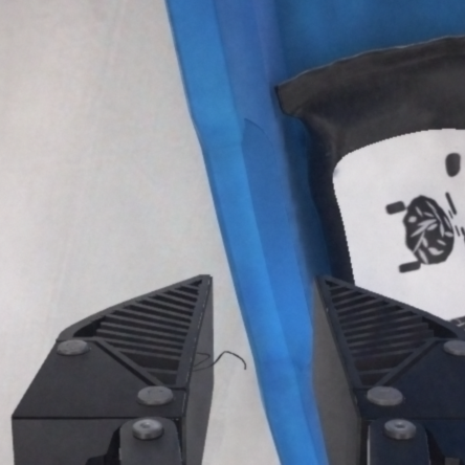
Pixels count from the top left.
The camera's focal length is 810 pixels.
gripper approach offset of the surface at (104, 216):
11.7 centimetres
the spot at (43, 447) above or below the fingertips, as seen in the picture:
Below
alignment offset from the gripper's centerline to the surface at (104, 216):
Left 5.5 centimetres and up 0.1 centimetres
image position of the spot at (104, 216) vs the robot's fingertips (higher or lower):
Higher
